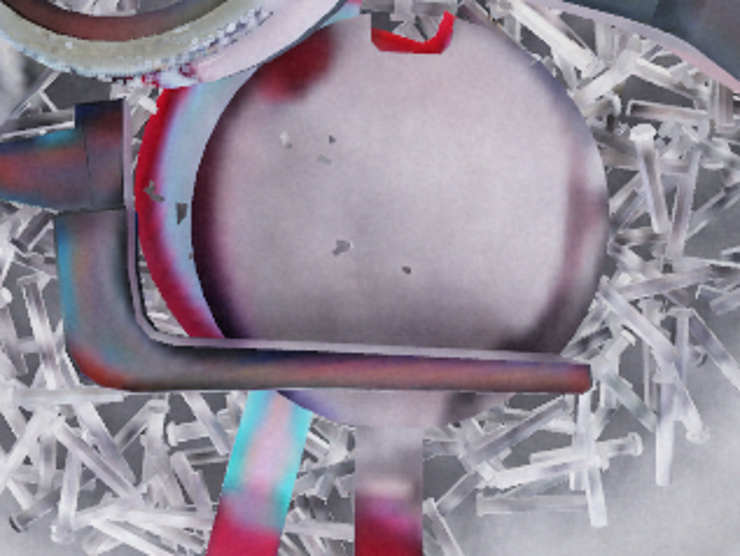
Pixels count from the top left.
(1) Please verify whether the lens is less than 30 centimetres from the round silver metal disc located at (470, 195).
Solution: yep
(2) Quick one: depth of the round flat disc located at (159, 160)?
Solution: 18.2 centimetres
(3) Let me know the depth of pixel (659, 183).
Solution: 18.9 centimetres
